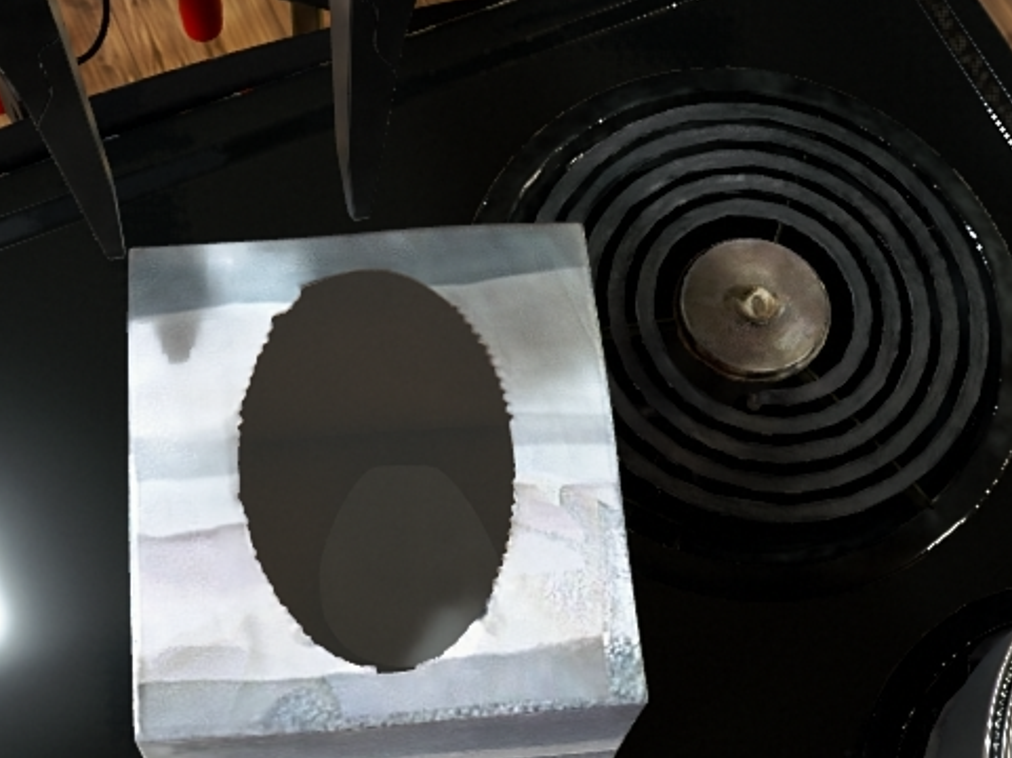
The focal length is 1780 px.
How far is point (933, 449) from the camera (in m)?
0.690
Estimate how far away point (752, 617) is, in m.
0.668
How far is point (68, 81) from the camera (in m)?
0.370
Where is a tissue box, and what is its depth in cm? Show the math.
Pixel: (459, 399)
Opposite edges: (130, 551), (624, 516)
Apparent span = sqrt((624 - 130)**2 + (551 - 516)**2) = 495 px
Real span ~ 11.1 cm
Distance = focal length * real span / apparent span = 1780 * 11.1 / 495 = 39.9 cm
